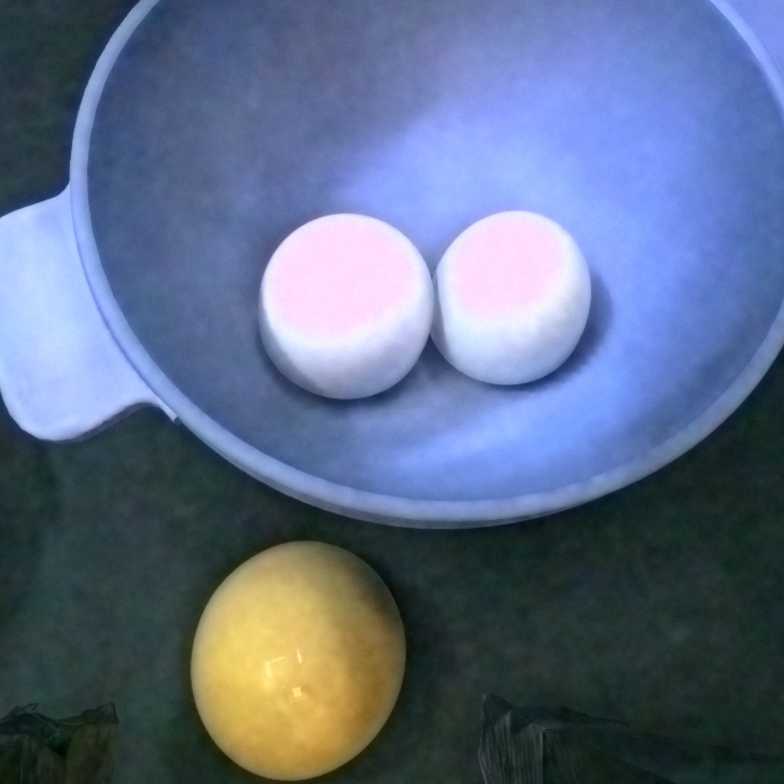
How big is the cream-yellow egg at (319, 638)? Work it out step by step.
Physical span ≈ 4.0 cm
Endpoints: (215, 743), (380, 578)
Span in pixels = √((380 − 215)² + (743 − 578)²) = 233 px
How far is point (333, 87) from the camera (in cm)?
14.5
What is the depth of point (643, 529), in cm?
13.5
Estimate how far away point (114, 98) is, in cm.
10.4
